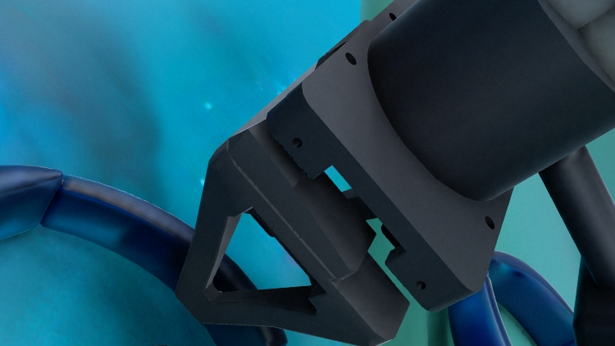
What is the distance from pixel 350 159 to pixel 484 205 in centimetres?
5.1

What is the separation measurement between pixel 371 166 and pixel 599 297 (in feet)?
0.272

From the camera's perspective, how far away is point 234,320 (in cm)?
22.3

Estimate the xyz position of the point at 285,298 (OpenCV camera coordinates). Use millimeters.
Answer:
(-7, 37, 208)

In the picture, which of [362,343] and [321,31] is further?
[321,31]

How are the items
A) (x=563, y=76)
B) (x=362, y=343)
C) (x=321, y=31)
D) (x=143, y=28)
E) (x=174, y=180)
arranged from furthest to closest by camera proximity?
(x=321, y=31), (x=143, y=28), (x=174, y=180), (x=362, y=343), (x=563, y=76)

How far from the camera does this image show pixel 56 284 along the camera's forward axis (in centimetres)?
25.4

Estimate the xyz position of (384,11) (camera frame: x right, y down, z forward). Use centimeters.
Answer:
(2.3, -4.9, 21.3)

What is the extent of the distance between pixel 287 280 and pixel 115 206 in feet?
0.399

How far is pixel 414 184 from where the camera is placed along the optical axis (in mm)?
172

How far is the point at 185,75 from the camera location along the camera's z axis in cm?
37.2

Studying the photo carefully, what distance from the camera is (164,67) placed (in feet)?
1.190

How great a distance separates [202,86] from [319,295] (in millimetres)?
217

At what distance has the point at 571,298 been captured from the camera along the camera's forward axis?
1.896 ft

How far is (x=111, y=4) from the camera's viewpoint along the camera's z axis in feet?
1.179

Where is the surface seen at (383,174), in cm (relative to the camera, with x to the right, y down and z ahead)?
(1.8, 0.0, 16.4)

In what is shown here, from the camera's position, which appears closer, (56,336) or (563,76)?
(563,76)

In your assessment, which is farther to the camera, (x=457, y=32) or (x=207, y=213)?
(x=207, y=213)

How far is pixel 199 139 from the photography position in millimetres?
353

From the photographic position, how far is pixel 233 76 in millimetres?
402

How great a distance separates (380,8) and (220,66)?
0.846 ft

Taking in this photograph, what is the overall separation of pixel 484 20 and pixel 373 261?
70 mm

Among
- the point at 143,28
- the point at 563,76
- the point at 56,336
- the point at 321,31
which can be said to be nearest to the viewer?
the point at 563,76
